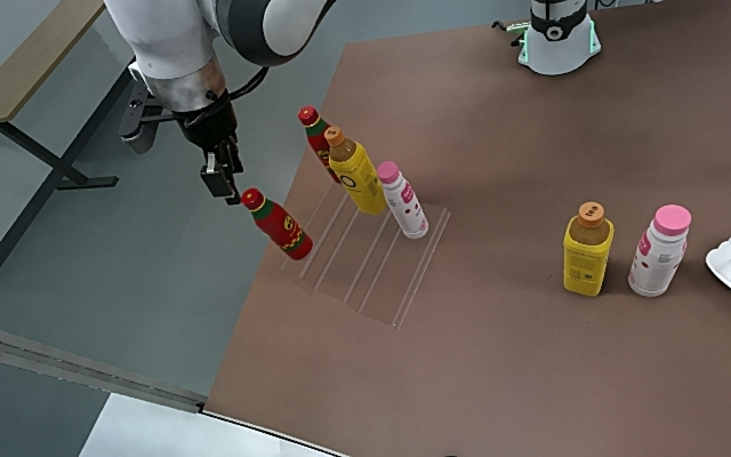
Operator: Find the depth of the red bottle located at 280,219.
Robot: 74.4 cm
Operator: Find the depth of the yellow bottle located at 588,243.
Robot: 60.5 cm
Operator: Find the depth of the spot at 455,382.
Robot: 74.6 cm
